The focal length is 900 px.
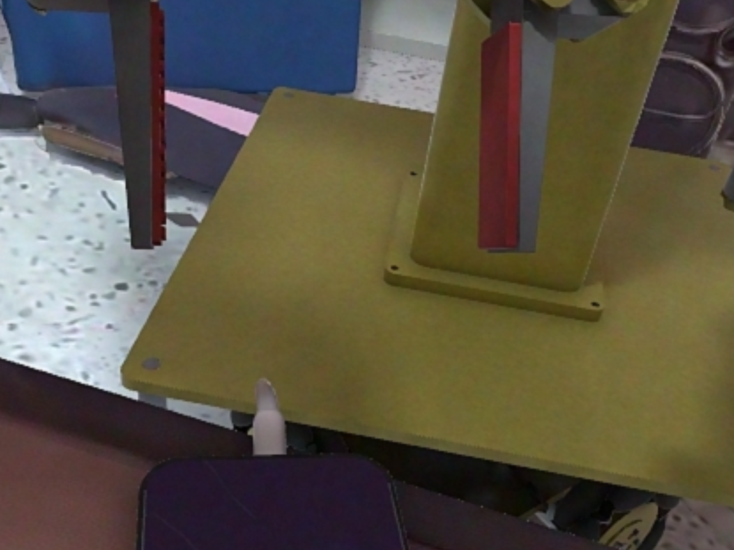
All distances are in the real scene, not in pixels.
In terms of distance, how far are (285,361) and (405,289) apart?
136mm

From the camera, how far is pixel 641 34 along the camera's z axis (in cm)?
60.1

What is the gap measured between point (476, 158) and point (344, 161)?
0.778 ft

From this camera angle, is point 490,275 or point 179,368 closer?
point 179,368

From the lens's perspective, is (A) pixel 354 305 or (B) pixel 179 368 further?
(A) pixel 354 305

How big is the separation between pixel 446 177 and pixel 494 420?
7.38 inches

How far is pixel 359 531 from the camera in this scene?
0.25 meters

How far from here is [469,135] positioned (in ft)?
2.15

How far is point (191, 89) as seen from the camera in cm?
153.8

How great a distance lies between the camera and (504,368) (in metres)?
0.65

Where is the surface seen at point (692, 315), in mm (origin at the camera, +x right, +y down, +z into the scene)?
(265, 34, 738)

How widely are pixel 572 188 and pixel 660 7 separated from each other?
138 mm

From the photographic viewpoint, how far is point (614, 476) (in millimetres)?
582

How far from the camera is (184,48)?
152.6 cm

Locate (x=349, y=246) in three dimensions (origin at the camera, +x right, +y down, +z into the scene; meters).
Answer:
(-0.016, -0.023, 0.757)

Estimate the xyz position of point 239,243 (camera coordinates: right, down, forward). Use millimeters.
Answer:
(-106, -26, 741)

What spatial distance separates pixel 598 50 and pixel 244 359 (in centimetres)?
31.8

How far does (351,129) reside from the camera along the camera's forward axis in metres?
0.94

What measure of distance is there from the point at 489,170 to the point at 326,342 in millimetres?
422

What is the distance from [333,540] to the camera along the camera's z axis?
244 millimetres
